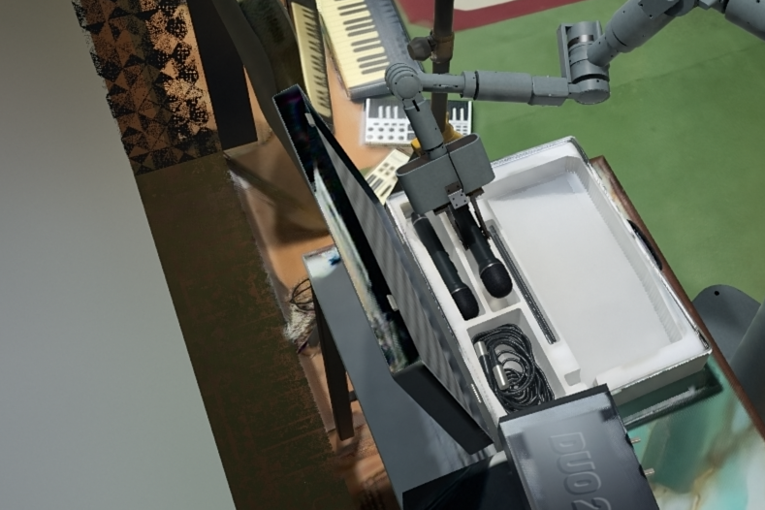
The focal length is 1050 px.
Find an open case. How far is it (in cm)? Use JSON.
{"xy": [361, 244], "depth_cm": 143.8}
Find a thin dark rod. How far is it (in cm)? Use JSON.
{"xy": [497, 238], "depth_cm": 192.6}
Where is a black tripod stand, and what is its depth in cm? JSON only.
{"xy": [444, 1], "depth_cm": 204.0}
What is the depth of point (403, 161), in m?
3.045
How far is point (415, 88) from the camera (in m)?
1.757
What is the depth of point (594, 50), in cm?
185.4
